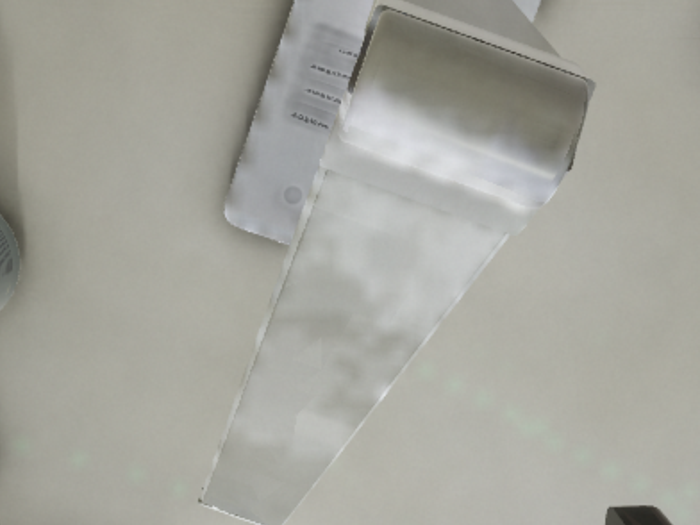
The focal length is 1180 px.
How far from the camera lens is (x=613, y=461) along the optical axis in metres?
0.586

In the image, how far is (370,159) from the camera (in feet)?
0.609

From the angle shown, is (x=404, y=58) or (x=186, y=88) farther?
(x=186, y=88)

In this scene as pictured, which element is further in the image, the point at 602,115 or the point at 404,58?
the point at 602,115

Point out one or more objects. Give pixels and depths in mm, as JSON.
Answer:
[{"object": "white desk lamp", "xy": [388, 129], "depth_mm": 170}]

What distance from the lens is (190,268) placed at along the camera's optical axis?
0.569 meters

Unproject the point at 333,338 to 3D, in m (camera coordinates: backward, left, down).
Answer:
(-0.261, 0.004, 0.017)

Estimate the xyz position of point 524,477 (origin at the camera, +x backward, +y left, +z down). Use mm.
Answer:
(-588, -86, 106)

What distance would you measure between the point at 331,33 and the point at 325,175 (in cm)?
34.7

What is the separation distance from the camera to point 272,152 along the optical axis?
542 mm

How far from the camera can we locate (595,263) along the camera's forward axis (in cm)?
56.9

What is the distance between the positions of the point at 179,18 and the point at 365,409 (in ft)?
0.998

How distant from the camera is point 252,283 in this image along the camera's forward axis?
57.1cm

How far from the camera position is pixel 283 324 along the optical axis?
26.2 centimetres

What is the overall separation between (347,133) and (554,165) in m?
0.030

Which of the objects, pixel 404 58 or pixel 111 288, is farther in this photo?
pixel 111 288

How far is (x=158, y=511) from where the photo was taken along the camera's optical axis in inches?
23.29

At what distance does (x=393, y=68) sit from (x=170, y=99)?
0.401 m
